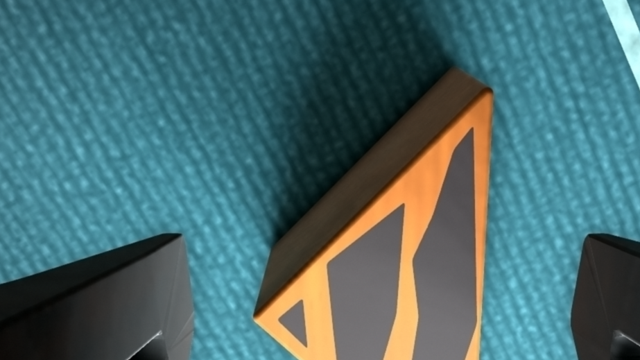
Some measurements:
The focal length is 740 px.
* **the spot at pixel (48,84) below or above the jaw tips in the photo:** above
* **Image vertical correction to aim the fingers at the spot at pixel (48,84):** up
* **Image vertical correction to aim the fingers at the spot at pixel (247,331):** down
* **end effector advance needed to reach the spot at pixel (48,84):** 1.0 in
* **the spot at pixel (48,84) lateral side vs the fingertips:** left
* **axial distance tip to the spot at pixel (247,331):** 0.7 in
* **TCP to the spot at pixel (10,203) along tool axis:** 0.9 in
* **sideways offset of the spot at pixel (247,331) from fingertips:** left by 0.9 in
